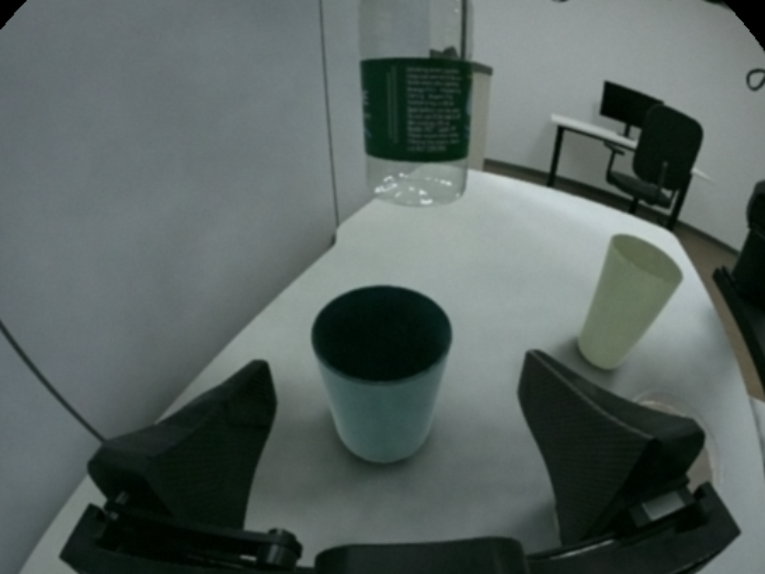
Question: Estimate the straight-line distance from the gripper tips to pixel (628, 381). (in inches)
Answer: Approximately 10.6 inches

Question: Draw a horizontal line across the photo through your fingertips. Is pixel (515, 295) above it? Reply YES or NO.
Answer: YES

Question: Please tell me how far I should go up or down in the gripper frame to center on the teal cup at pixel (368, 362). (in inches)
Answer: Down by 2.2 inches

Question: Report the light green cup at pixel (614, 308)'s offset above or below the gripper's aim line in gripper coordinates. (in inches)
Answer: Down by 0.6 inches

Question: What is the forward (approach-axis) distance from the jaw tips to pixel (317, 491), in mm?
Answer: Approximately 30 millimetres

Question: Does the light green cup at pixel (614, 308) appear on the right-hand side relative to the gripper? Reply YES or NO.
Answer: YES

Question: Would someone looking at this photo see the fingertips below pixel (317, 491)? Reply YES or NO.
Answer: NO

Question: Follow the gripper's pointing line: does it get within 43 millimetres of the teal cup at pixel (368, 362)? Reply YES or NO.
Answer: NO

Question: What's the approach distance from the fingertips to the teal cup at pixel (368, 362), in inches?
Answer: Approximately 3.8 inches

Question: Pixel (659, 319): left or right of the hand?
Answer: Right

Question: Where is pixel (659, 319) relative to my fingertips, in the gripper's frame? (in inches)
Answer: Right by 13.6 inches / down by 2.3 inches / forward by 7.5 inches

